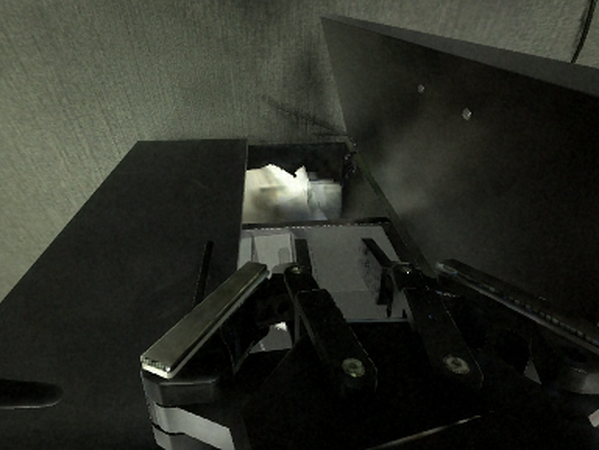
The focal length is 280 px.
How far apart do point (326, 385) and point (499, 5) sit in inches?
42.18

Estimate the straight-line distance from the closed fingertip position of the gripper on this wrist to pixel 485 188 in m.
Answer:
0.142

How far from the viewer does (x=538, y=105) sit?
152 mm

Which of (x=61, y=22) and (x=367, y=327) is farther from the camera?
(x=61, y=22)

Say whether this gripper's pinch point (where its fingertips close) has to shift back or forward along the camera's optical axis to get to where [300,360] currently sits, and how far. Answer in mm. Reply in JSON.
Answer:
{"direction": "back", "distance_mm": 92}

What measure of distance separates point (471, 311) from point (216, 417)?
10.5 cm

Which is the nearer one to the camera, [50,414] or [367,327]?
[367,327]

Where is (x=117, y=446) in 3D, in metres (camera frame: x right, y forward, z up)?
(-0.164, 0.246, -0.198)

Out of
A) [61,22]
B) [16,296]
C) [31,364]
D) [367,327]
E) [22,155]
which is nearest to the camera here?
[367,327]

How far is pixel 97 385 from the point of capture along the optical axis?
283 millimetres

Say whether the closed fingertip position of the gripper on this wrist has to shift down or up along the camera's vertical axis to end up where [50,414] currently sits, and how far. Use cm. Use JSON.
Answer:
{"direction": "down", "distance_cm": 16.5}

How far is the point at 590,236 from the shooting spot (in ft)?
0.487

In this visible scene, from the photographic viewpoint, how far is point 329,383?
7.2cm

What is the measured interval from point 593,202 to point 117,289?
1.532ft

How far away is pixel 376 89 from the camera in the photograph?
41.5cm

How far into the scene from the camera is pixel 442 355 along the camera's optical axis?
0.244 ft

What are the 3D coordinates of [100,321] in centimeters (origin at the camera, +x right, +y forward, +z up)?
(-24.8, 33.9, -11.9)

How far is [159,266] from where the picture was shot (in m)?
0.413

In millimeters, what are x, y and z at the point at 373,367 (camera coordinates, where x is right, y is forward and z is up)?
(18, 70, -35)

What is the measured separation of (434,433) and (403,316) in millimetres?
68

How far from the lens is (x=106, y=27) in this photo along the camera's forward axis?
689 millimetres

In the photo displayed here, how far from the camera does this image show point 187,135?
87.9 centimetres

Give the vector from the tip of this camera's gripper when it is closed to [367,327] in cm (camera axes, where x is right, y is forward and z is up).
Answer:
(0.3, -7.9, -1.6)

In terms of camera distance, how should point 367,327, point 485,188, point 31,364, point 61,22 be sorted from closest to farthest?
point 367,327, point 485,188, point 31,364, point 61,22

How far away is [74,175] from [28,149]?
13.4 centimetres

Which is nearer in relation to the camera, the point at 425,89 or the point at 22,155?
the point at 425,89

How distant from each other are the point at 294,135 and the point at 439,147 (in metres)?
0.696
